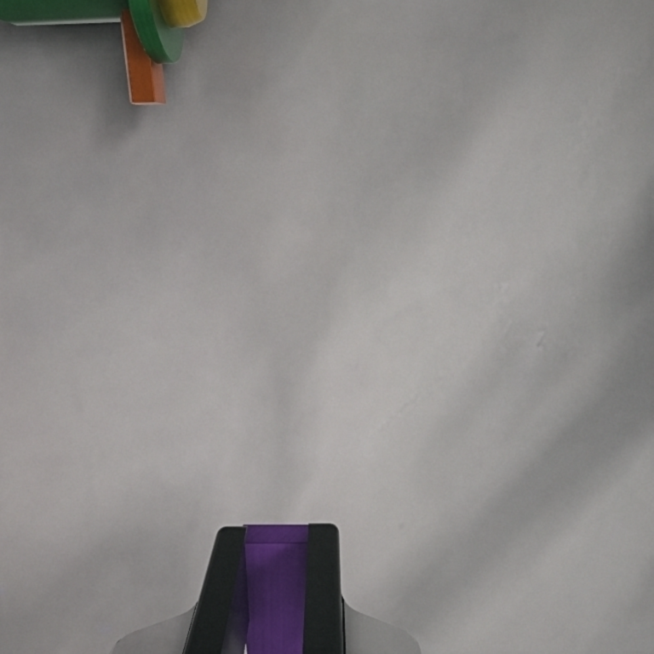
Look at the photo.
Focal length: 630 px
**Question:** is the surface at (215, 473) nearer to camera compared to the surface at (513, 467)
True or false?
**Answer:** true

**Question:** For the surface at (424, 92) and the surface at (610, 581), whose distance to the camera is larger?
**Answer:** the surface at (610, 581)

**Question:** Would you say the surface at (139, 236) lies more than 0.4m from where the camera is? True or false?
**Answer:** false

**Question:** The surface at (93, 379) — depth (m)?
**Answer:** 0.169m

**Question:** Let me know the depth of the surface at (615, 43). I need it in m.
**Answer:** 0.187m

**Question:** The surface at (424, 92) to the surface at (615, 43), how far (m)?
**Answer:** 0.063m

